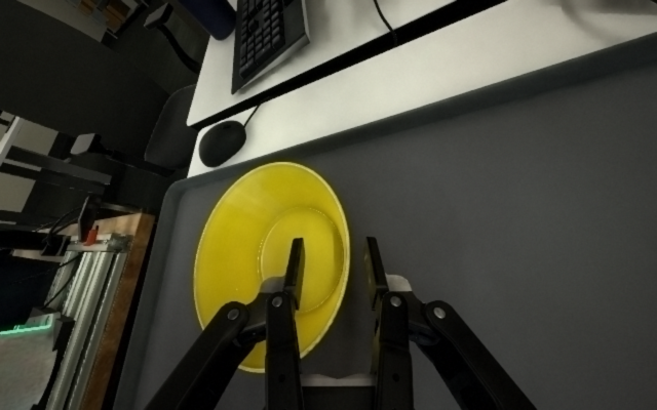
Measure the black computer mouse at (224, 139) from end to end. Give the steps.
Real span: about 9.3 cm
Opposite edges: (200, 159), (242, 125)
Span in the image = sqrt((242 - 200)^2 + (159 - 125)^2) = 54 px
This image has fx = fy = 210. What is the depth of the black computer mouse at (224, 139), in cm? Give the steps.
Depth = focal length * real span / span in the image = 210 * 9.3 / 54 = 36.2 cm
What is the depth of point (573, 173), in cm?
15.4
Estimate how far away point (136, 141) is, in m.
1.168
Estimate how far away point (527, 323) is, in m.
0.144
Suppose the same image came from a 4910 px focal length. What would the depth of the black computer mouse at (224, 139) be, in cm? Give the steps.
Depth = focal length * real span / span in the image = 4910 * 9.3 / 54 = 845.6 cm
